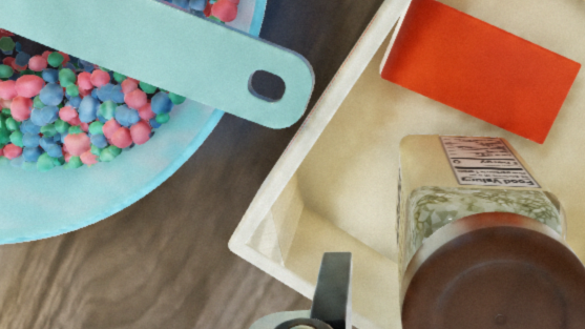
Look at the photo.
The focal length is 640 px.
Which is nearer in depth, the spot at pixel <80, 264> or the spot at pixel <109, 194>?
the spot at pixel <109, 194>
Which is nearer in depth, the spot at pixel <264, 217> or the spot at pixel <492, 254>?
the spot at pixel <492, 254>
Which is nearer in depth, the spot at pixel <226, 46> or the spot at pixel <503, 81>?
the spot at pixel <226, 46>
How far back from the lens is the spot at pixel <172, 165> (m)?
0.186 m
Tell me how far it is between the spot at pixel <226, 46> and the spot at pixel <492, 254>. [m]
0.085 m
